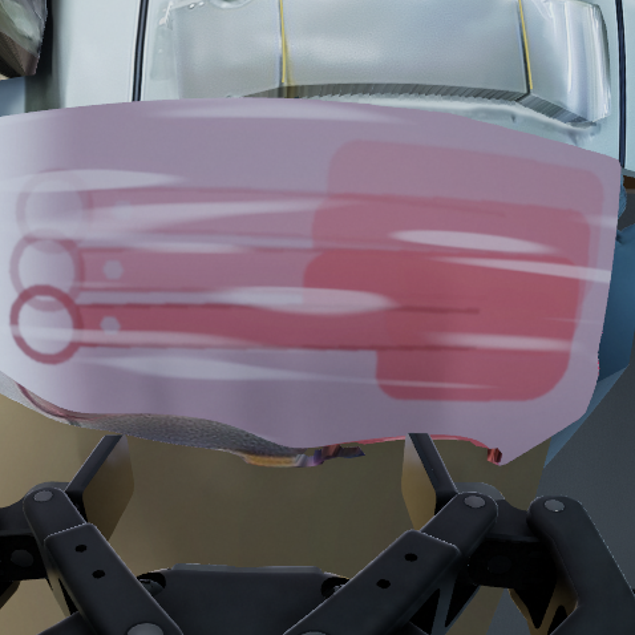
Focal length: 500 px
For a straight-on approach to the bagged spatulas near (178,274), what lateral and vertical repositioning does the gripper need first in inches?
left: 1.2 in, then up: 2.2 in
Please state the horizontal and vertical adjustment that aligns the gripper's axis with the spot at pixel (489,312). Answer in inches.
right: 3.1 in, then up: 1.7 in
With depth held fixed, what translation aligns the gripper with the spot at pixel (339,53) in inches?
right: 1.4 in, then up: 6.8 in
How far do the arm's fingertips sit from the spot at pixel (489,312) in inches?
3.6 in
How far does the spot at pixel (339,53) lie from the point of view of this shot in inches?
10.5 in
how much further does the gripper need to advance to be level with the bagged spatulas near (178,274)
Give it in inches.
0.7 in
